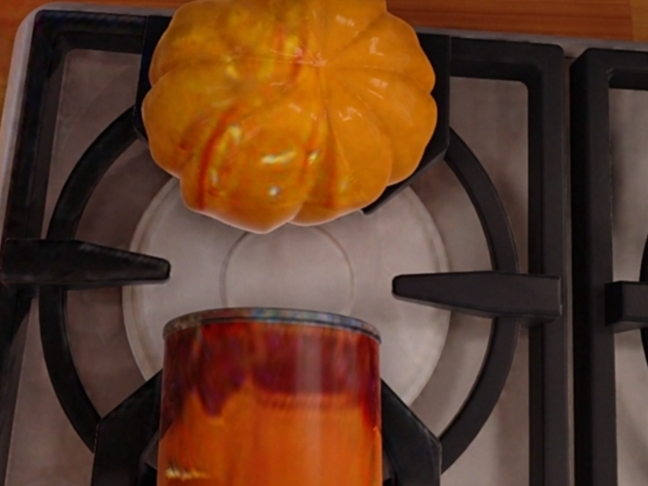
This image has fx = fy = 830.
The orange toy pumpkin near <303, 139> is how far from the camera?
159 mm
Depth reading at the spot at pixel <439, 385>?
207 mm
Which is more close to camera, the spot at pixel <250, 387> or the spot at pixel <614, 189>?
the spot at pixel <250, 387>
